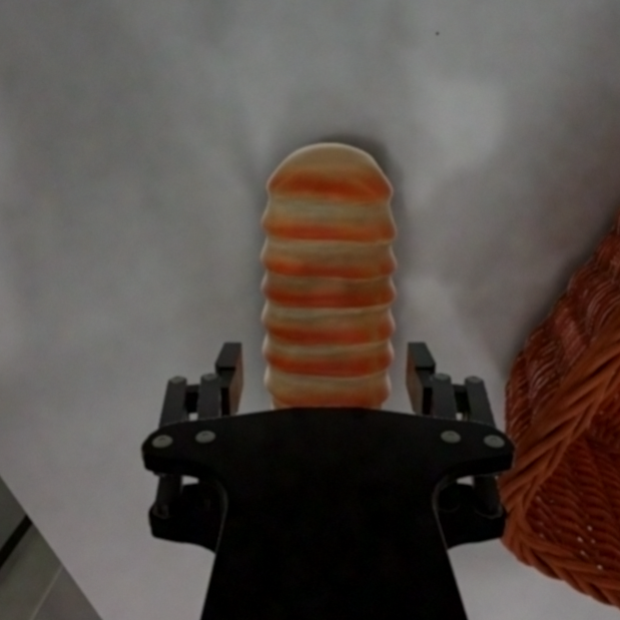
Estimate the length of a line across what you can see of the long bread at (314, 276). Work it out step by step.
Actual size ≈ 5.8 cm
Edge pixels: (264, 276), (390, 276)
Size in pixels = 390 − 264 = 126 px
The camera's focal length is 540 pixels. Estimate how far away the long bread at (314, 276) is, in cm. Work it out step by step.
Distance = focal length × actual size ÷ size in pixels = 540 × 5.8 ÷ 126 = 24.9 cm
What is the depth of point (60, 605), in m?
1.284
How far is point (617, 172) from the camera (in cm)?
26.7
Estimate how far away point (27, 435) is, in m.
0.309
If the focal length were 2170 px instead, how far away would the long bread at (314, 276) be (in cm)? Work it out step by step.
Distance = focal length × actual size ÷ size in pixels = 2170 × 5.8 ÷ 126 = 99.9 cm
